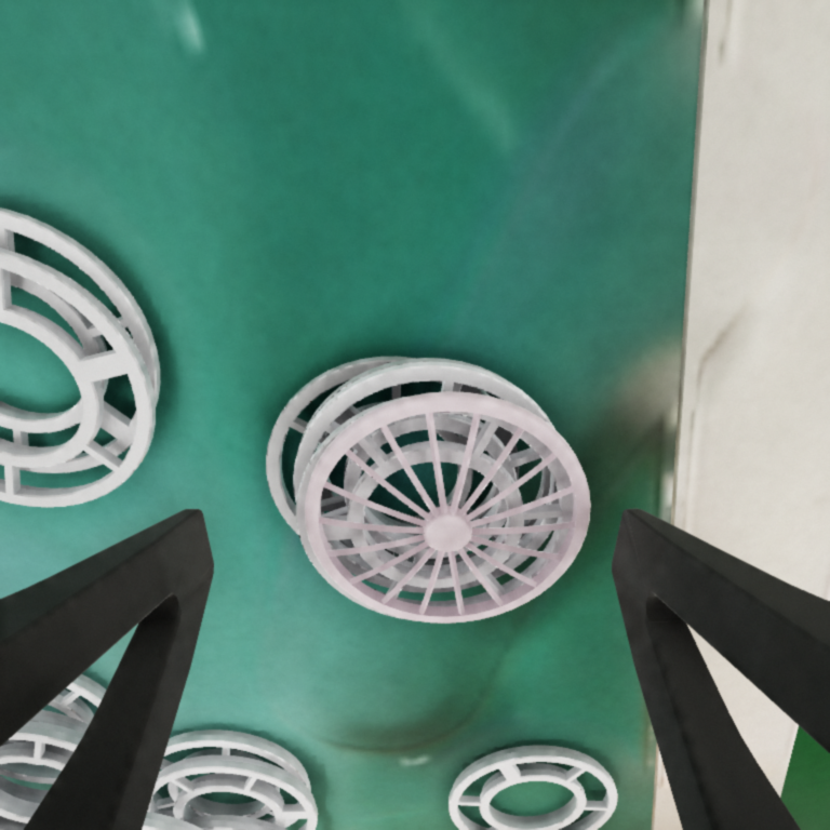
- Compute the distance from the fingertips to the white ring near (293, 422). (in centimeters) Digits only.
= 3.3
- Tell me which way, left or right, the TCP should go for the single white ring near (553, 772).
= right
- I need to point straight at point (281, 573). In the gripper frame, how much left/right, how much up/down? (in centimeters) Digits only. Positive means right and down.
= (-3.2, 3.1)
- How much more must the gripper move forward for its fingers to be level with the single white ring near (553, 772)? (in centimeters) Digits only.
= 2.1
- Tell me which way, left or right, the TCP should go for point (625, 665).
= right
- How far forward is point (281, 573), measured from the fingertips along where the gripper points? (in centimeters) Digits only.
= 2.3
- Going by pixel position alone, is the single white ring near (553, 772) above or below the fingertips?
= Below
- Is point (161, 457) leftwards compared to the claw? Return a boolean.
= True
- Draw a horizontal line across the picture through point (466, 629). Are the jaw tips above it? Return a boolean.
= True
